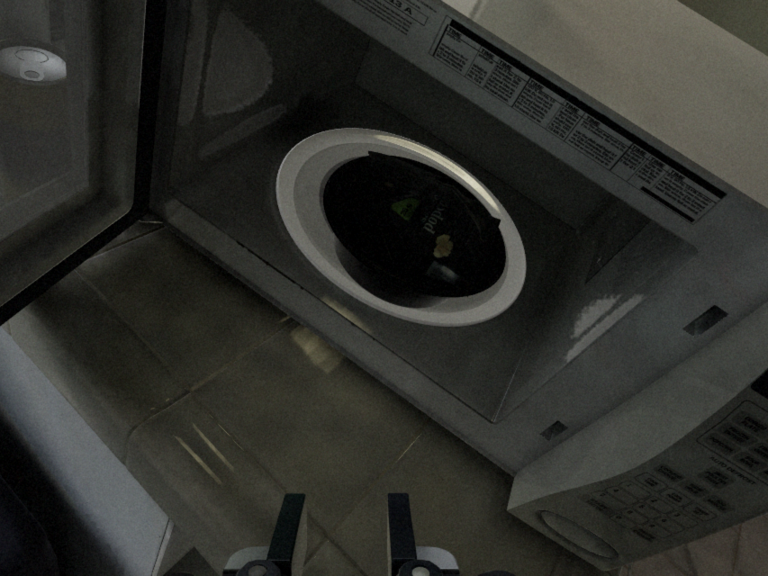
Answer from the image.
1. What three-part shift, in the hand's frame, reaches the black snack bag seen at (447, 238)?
7.2 cm right / 7.4 cm up / 28.1 cm forward
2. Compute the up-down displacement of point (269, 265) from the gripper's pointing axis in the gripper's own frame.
4.9 cm up
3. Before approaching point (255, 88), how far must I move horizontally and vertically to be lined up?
10.0 cm left / 20.9 cm up
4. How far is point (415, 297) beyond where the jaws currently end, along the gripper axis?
29.1 cm
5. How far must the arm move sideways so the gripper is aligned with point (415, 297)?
4.8 cm right
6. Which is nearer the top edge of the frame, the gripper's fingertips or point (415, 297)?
Point (415, 297)
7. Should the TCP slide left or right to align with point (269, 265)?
Left
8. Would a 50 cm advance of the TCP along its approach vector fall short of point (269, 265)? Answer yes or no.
No
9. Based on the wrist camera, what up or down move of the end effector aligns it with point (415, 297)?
2.2 cm up
